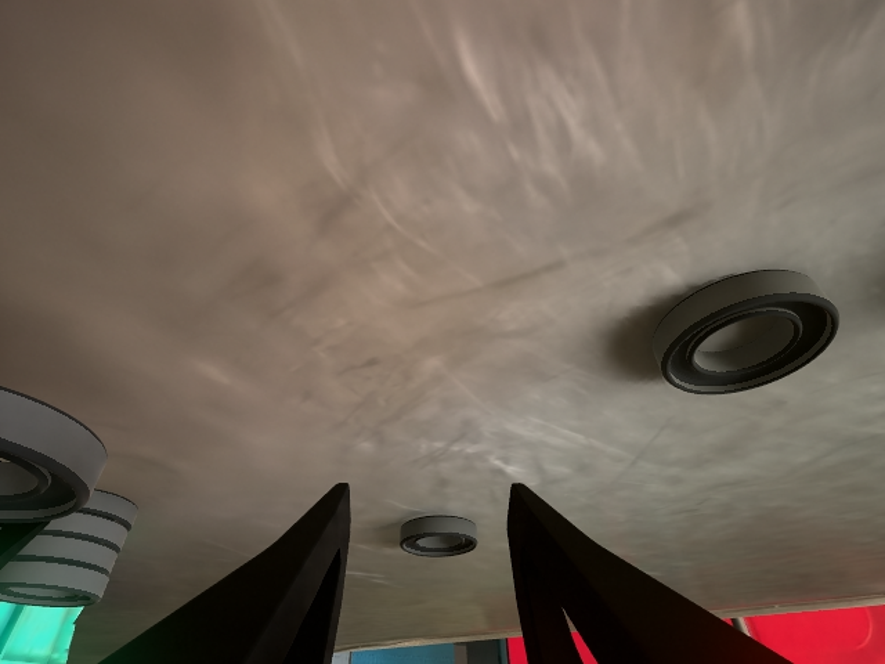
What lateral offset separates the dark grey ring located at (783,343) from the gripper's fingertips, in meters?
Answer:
right: 0.169 m
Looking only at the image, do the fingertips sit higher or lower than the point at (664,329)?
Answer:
lower
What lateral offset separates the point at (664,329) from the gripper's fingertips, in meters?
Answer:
right: 0.112 m
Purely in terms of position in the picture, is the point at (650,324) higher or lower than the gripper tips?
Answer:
higher
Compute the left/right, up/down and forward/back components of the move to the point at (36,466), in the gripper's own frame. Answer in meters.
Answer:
left: 0.126 m; down: 0.013 m; forward: 0.037 m
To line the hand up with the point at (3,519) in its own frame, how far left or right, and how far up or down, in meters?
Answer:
left: 0.156 m; down: 0.044 m
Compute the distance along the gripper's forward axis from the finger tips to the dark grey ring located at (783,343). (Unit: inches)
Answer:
4.0 in
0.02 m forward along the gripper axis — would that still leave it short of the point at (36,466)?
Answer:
yes
